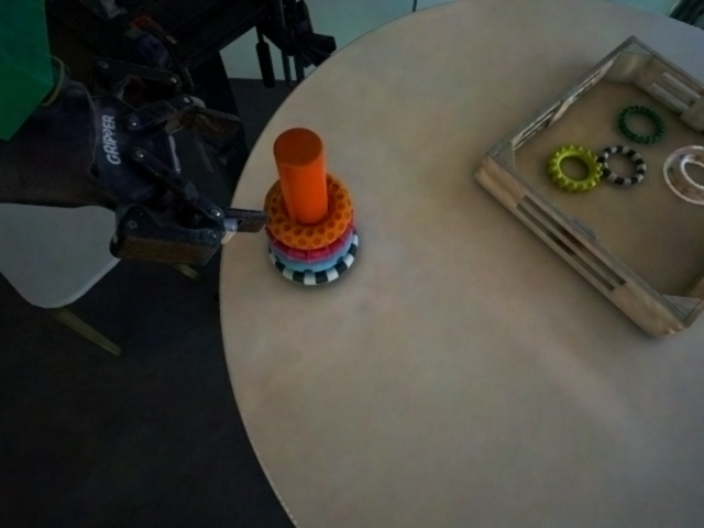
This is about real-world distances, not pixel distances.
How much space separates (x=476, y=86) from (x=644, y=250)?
0.313m

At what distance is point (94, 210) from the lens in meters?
1.205

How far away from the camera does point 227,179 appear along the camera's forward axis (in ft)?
3.584

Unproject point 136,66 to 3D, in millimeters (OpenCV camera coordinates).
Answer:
(-153, -140, 299)

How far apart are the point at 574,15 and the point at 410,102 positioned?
0.324 meters

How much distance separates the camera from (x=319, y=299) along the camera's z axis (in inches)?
19.20

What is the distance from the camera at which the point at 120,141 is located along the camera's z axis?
0.264m

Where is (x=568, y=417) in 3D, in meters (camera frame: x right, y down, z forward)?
(0.229, 0.163, 0.447)

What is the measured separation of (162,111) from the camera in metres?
0.288

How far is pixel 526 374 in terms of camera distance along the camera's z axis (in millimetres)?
462

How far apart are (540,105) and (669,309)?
325 mm

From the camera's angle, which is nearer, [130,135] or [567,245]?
[130,135]

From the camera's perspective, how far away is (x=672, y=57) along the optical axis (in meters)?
0.639

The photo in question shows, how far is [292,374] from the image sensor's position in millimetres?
456

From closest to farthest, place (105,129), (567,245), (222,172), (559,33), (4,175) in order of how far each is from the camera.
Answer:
(4,175), (105,129), (567,245), (559,33), (222,172)

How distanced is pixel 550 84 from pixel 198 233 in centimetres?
57.5

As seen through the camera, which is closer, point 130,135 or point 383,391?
point 130,135
